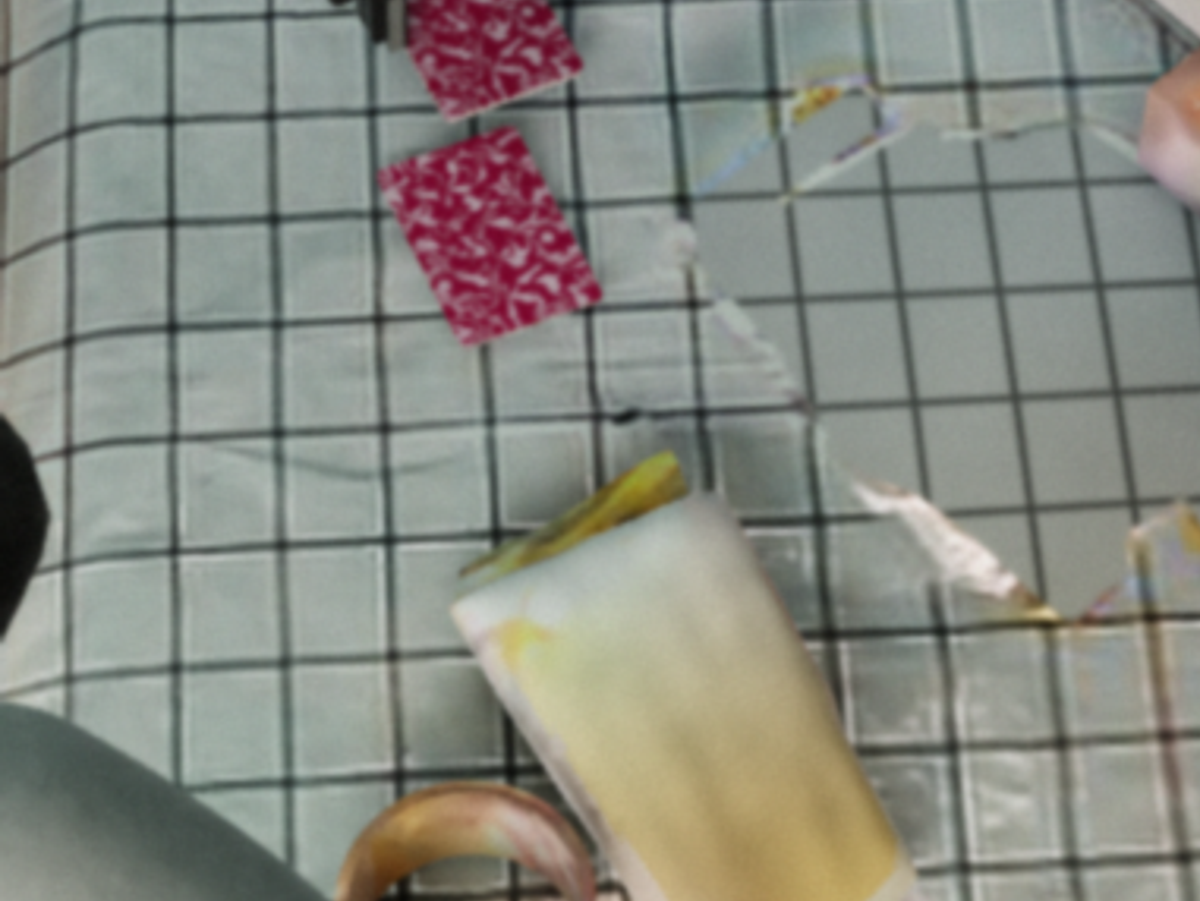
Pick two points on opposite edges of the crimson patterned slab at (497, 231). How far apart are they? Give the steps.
True size ≈ 5.7 cm
Edges: (422, 269), (554, 204)
Size in pixels = √((554 - 422)² + (269 - 204)²) = 147 px
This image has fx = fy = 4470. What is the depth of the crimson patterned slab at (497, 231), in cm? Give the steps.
Distance = focal length × true size / size in pixels = 4470 × 5.7 / 147 = 173.3 cm
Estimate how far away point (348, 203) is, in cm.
169.4
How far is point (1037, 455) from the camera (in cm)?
164.2
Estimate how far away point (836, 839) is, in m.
1.501
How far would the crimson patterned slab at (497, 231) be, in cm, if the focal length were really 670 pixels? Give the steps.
Distance = focal length × true size / size in pixels = 670 × 5.7 / 147 = 26.0 cm
